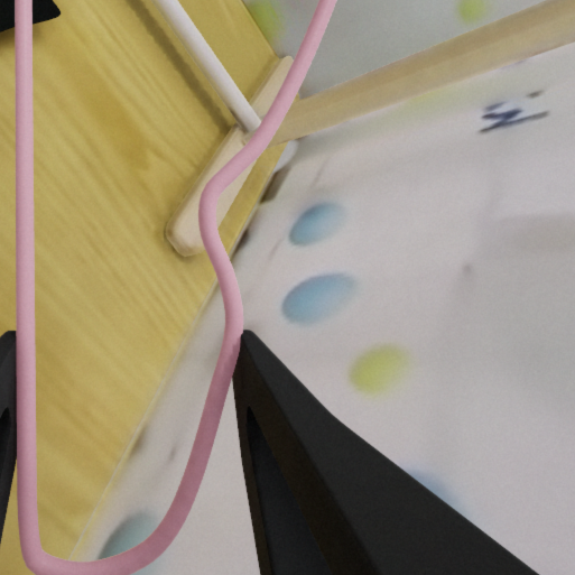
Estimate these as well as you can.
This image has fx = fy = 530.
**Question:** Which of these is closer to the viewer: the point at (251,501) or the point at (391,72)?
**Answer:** the point at (251,501)

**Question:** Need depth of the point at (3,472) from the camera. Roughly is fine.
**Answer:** about 4 inches

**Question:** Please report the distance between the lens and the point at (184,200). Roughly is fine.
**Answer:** about 12 inches

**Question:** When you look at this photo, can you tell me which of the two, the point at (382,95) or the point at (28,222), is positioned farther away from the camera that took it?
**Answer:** the point at (382,95)

